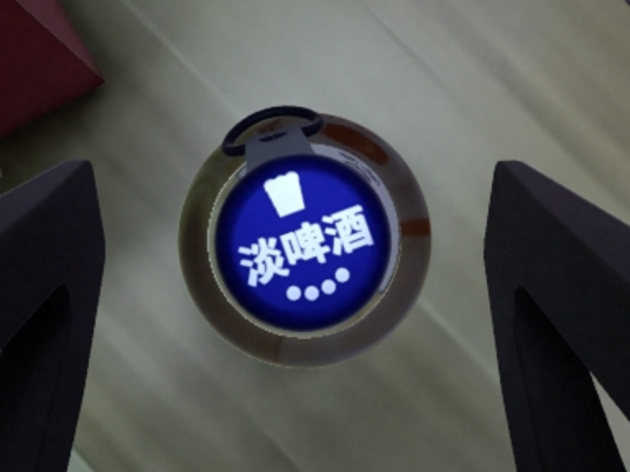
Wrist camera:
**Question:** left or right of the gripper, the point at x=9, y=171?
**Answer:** left

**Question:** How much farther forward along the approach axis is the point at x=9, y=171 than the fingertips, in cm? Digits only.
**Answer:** 20.8

